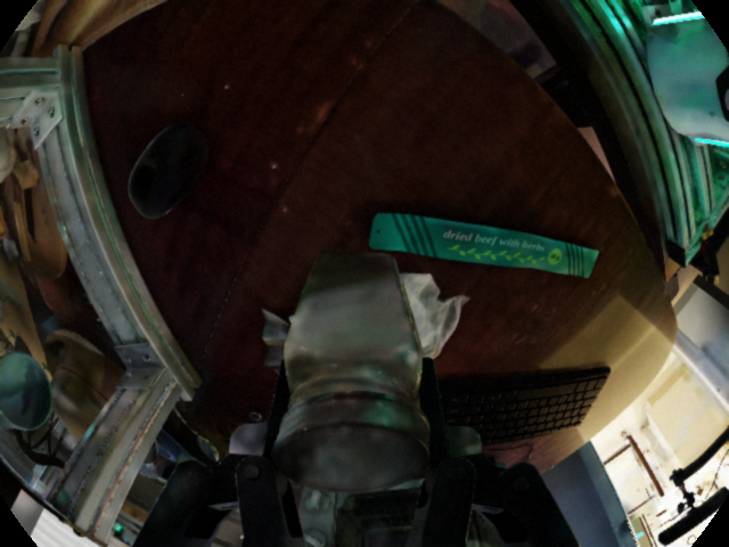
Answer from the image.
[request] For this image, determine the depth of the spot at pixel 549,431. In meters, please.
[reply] Roughly 0.368 m.
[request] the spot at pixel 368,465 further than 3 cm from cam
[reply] Yes.
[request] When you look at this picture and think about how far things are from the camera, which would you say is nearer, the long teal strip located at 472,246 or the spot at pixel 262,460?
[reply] The spot at pixel 262,460.
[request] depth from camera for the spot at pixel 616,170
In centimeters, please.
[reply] Roughly 30.4 cm.
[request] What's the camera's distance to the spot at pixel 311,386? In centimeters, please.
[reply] Roughly 7.5 cm.
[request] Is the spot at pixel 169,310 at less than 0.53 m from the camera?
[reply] Yes.
